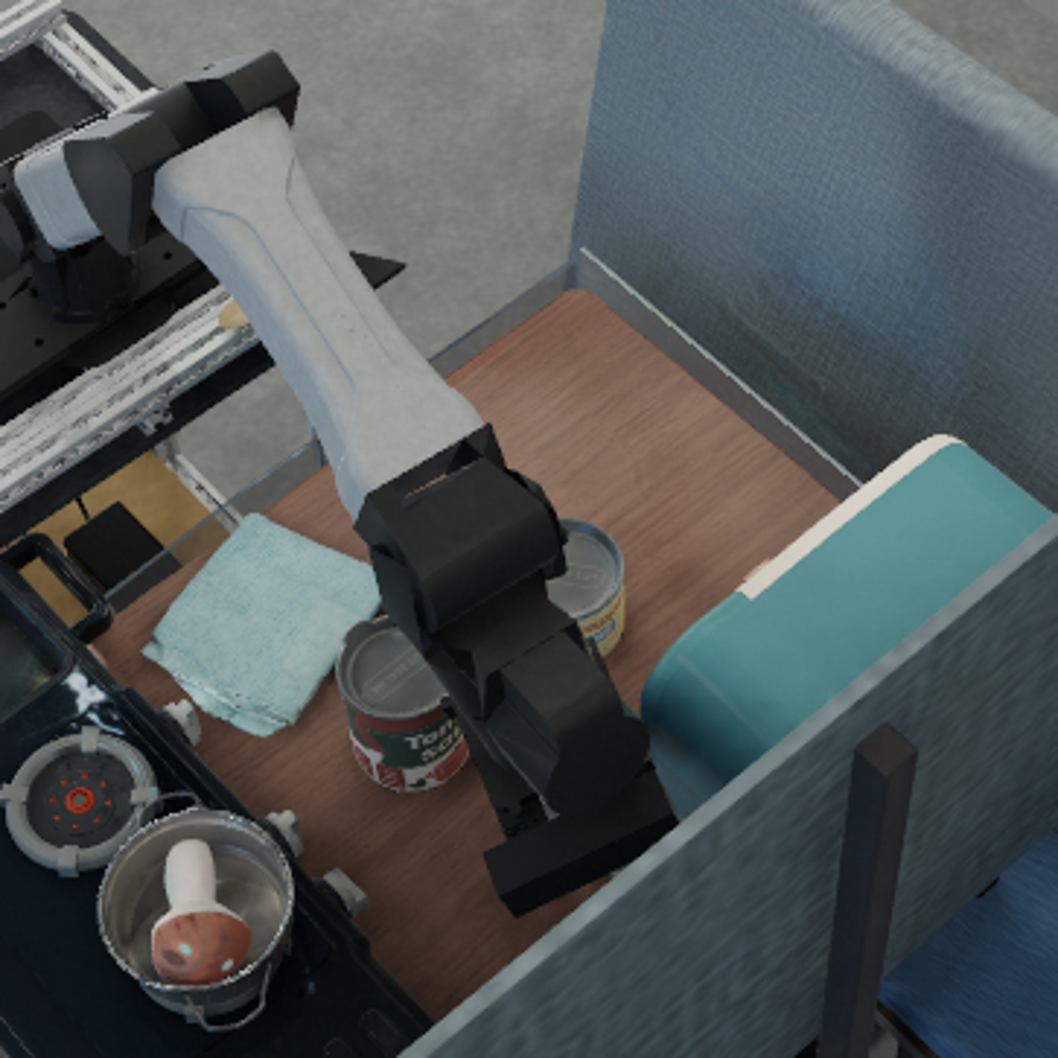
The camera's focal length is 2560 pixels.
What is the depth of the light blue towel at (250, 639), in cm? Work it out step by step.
Real size ≈ 12.0 cm
Endpoints: (201, 707), (320, 545)
Size in the image = √((320 - 201)² + (707 - 545)²) = 201 px
Distance from the camera = focal length · real size / size in the image = 2560 · 12.0 / 201 = 152.8 cm
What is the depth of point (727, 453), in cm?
151.3
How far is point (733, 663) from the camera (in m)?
1.250
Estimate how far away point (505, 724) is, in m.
1.156
